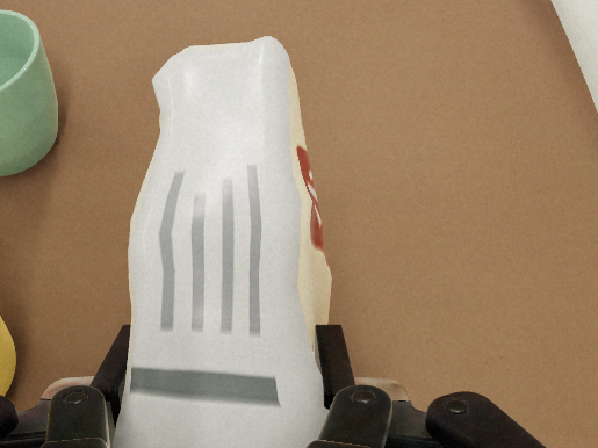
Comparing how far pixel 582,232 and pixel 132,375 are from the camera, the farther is pixel 582,232.
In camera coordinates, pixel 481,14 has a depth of 37.1 centimetres.
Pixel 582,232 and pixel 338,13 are 19.6 centimetres apart.
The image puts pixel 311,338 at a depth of 13.8 centimetres.
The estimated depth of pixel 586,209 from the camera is 30.0 centimetres.
